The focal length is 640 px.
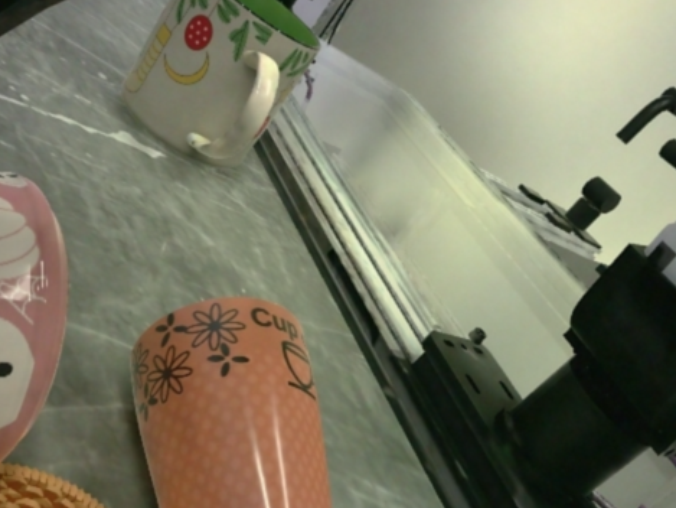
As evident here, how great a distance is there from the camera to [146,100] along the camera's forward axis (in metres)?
0.437

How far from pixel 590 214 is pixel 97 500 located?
1246 millimetres

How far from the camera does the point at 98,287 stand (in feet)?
0.975

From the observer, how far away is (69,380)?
248 mm

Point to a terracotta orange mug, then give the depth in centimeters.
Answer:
(229, 450), 20.3 centimeters

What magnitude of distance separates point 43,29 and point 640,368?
1.473 ft

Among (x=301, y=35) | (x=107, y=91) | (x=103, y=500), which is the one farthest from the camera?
(x=301, y=35)

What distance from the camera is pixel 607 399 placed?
343mm

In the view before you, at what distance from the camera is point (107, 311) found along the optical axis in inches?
11.39

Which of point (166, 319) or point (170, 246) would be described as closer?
point (166, 319)

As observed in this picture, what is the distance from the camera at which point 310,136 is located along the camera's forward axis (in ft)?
2.210

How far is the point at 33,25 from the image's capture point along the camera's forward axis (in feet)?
1.511

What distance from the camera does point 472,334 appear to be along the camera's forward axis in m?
0.436

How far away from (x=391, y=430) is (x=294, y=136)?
36.2 cm

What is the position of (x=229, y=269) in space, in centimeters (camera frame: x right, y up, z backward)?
(-6.4, -0.9, -38.0)

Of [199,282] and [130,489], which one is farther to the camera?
[199,282]

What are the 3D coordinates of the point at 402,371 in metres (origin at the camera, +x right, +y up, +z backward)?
(0.042, -0.077, -0.418)

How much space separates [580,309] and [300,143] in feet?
1.255
